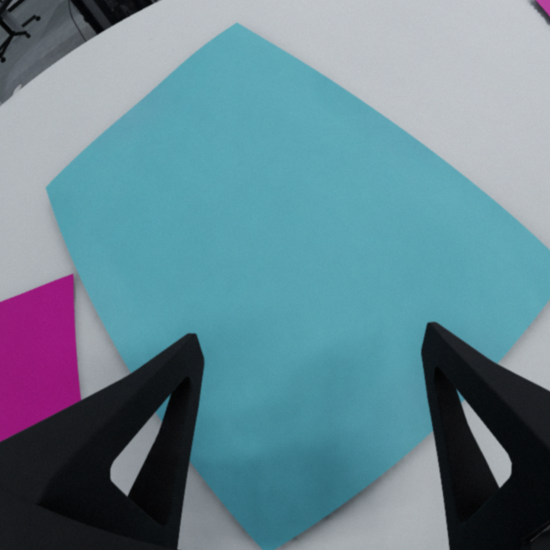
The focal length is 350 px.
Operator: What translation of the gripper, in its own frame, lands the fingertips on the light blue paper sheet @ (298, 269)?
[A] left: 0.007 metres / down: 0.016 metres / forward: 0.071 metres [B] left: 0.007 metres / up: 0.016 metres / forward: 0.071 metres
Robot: [A] left: 0.007 metres / down: 0.016 metres / forward: 0.071 metres
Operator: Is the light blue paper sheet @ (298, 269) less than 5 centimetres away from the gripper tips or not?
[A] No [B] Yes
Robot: [A] No
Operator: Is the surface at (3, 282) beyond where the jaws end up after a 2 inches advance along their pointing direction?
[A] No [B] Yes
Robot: [B] Yes
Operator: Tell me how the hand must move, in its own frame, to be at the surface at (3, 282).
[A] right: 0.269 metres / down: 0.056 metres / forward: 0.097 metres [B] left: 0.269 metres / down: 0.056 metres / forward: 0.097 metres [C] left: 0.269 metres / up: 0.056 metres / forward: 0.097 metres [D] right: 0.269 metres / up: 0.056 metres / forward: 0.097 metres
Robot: [B] left: 0.269 metres / down: 0.056 metres / forward: 0.097 metres
